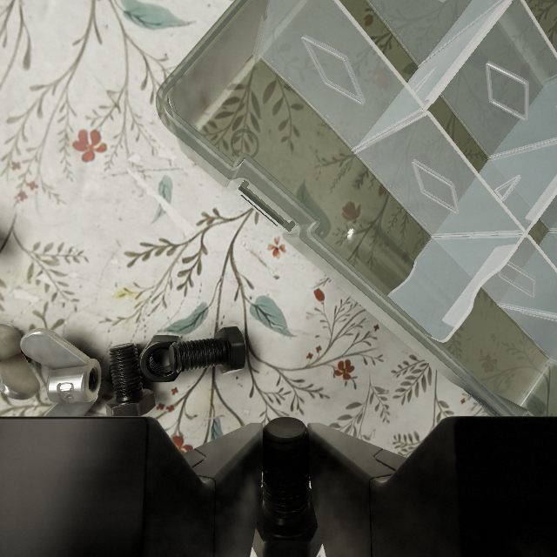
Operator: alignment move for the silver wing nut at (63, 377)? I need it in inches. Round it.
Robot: 4 inches left, then 0 inches up
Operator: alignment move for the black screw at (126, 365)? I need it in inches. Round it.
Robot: 3 inches left, then 1 inch up
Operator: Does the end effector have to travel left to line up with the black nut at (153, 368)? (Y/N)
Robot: Y
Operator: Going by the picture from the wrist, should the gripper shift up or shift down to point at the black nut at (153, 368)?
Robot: Up
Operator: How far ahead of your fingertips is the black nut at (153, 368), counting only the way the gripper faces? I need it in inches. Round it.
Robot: 2 inches
